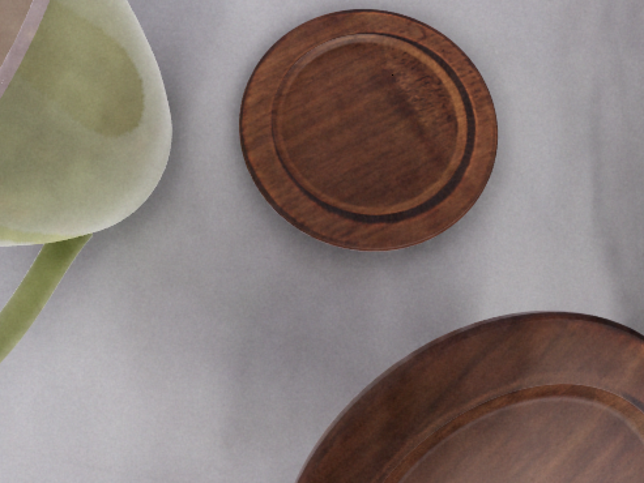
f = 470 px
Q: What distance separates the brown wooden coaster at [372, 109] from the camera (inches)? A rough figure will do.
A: 6 inches
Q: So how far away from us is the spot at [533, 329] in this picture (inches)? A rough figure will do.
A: 3 inches
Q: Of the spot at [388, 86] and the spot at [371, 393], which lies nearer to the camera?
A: the spot at [371, 393]
